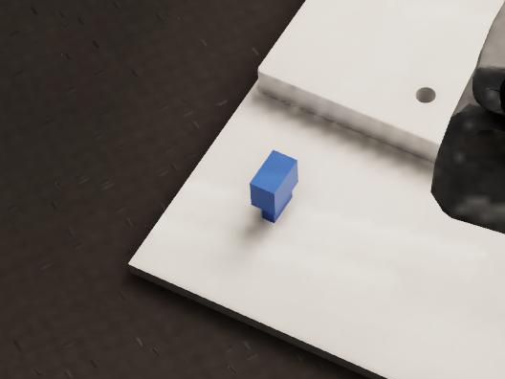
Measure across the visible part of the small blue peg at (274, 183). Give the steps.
Actual size ≈ 2.6 cm
Opposite edges: (259, 207), (292, 157)
Size in the image = √((292 − 259)² + (207 − 157)²) = 60 px
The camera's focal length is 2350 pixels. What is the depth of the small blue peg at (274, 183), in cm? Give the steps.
Distance from the camera = focal length × actual size ÷ size in the image = 2350 × 2.6 ÷ 60 = 101.8 cm
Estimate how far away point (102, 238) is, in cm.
104.5
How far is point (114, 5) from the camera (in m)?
1.121
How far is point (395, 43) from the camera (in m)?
1.078
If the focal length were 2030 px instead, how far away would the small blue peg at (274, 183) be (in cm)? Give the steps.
Distance from the camera = focal length × actual size ÷ size in the image = 2030 × 2.6 ÷ 60 = 88.0 cm
